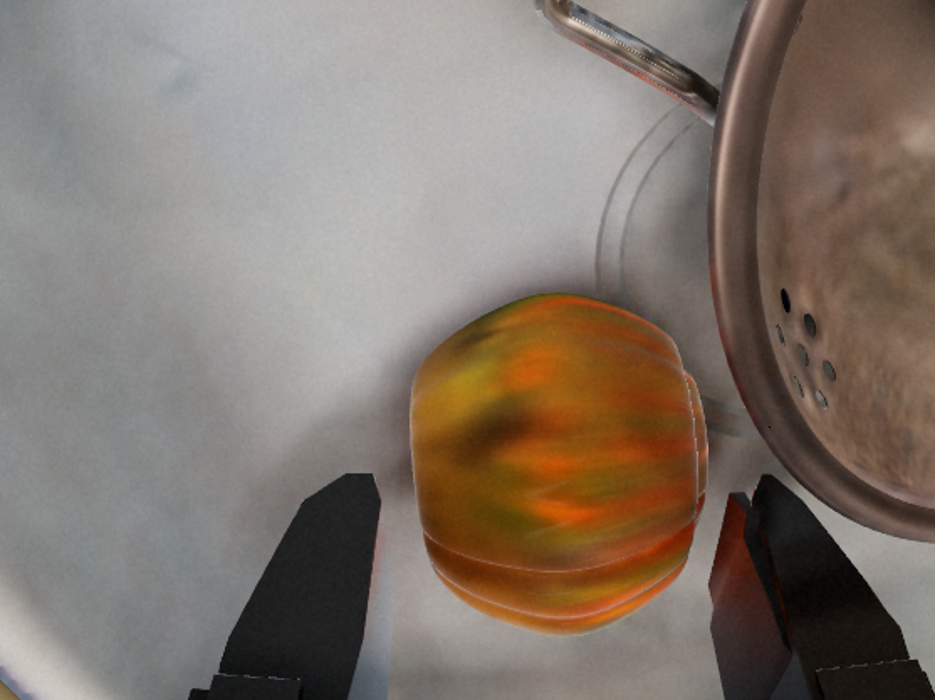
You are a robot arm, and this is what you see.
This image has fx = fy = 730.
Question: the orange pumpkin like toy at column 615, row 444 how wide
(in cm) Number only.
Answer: 4.5

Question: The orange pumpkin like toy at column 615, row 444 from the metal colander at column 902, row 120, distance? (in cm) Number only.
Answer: 6.2

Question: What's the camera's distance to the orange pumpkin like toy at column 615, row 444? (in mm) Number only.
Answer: 97

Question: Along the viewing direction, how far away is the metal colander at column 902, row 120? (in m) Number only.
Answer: 0.082

